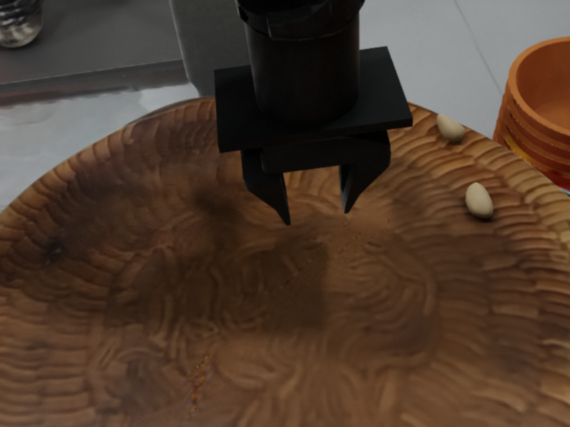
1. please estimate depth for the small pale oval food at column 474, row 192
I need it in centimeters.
Around 46.3 centimeters.
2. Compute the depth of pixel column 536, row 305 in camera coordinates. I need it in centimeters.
I'd say 41.2 centimeters.
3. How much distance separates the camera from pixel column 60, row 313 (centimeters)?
I'd estimate 44.1 centimeters.
